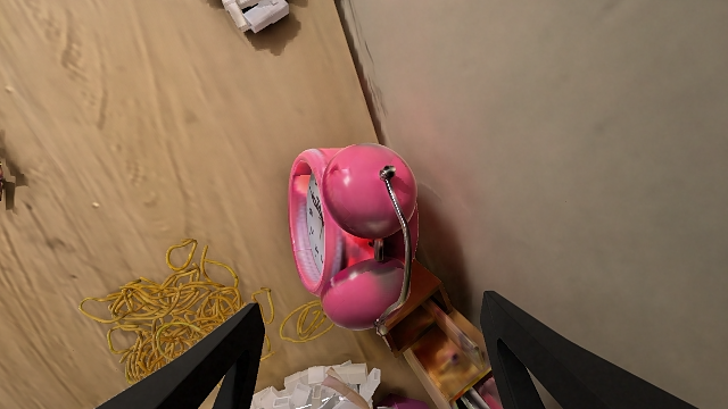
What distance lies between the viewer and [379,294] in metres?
0.156

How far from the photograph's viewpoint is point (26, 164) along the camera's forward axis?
201 mm

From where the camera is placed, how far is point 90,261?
222 mm

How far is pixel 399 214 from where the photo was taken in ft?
0.455

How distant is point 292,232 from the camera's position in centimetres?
23.3

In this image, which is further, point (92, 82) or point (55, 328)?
point (55, 328)

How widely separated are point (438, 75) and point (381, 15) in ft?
0.197

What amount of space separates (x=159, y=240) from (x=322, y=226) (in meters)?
0.120

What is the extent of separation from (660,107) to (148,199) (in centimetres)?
26.0

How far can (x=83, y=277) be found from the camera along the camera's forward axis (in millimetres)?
223

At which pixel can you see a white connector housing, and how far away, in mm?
[264, 18], 206 mm

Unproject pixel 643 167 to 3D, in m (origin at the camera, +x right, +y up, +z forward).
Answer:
(0.071, 0.009, 0.085)

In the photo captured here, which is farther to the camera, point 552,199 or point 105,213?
point 105,213

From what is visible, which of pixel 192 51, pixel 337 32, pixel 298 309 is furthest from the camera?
pixel 298 309

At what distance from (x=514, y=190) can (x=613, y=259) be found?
0.143ft

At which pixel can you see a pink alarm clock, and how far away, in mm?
(362, 189), 145 mm

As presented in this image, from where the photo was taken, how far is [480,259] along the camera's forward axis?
0.643ft

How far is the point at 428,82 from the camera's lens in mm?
169

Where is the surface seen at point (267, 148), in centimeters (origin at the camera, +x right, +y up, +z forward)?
(-6.9, 4.0, 23.7)
